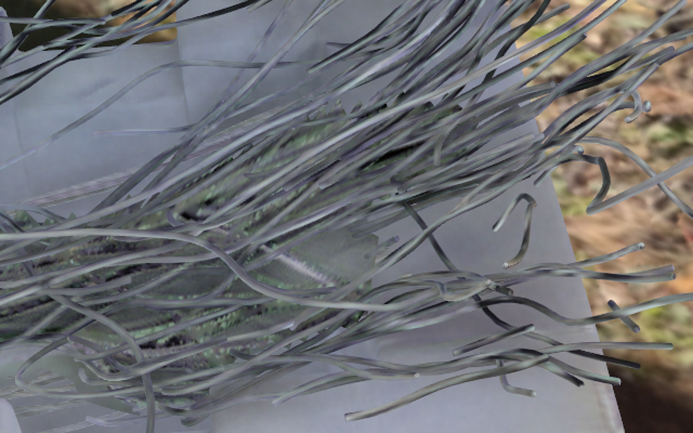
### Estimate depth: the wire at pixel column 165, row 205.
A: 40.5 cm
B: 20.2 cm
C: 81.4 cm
C

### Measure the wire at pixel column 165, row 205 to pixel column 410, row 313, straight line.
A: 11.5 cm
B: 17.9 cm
A

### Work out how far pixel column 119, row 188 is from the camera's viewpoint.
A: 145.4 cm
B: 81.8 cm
B

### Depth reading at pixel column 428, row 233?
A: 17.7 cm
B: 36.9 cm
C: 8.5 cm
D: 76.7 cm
D

